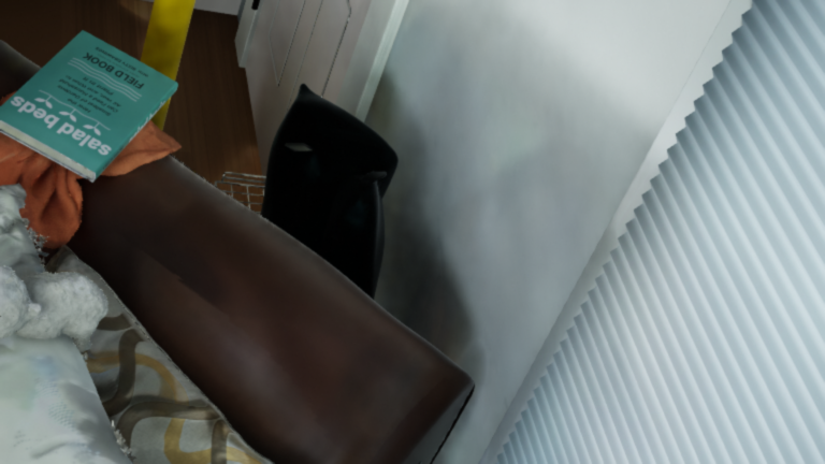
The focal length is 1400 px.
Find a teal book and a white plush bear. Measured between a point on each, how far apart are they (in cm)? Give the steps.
Teal book: at (61, 121), depth: about 191.0 cm
White plush bear: at (31, 308), depth: about 160.1 cm
Offset in the image plane: about 24.2 cm
Depth offset = 191.0 - 160.1 = 30.9 cm
Total distance = sqrt(offset in the image plane^2 + depth offset^2) = sqrt(24.2^2 + 30.9^2) = 39.2 cm
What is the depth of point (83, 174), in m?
1.885
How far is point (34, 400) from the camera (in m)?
1.569
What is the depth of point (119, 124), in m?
1.947
